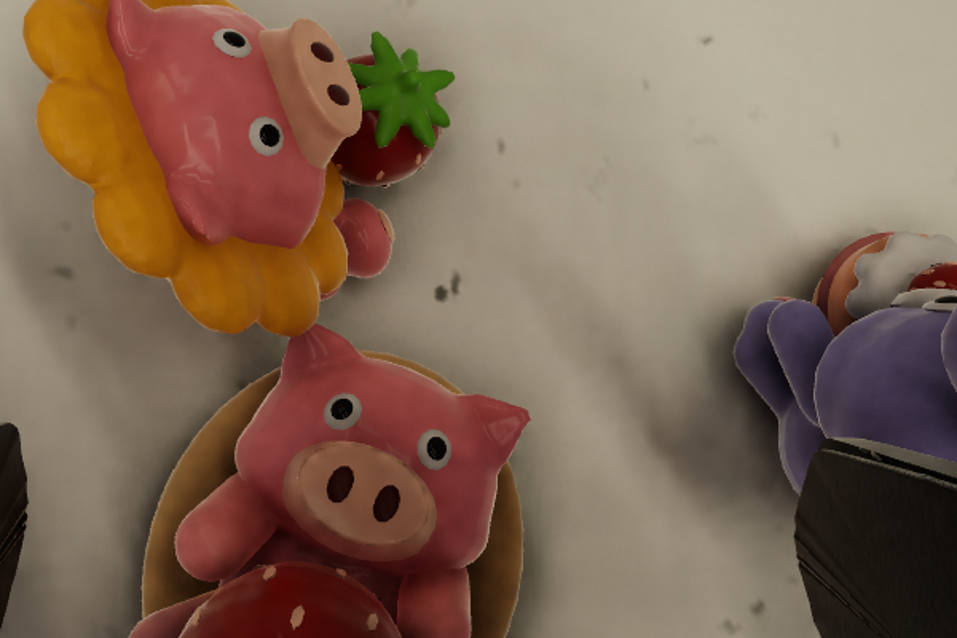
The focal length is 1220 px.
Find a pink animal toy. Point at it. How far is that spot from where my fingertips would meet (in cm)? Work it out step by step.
Where the fingertips would meet: at (398, 413), depth ~ 12.1 cm
Pink animal toy: at (297, 618), depth ~ 13.9 cm
Forward = object depth - fingertip depth = 13.9 - 12.1 = 1.8 cm
Right of the fingertips ~ -1.1 cm
Down from the fingertips ~ 2.5 cm
Straight-line distance = sqrt(forward**2 + right**2 + down**2) = sqrt(1.8**2 + (-1.1)**2 + 2.5**2) = 3.3 cm
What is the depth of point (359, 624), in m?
0.142
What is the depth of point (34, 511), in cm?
19.1
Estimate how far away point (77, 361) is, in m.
0.196
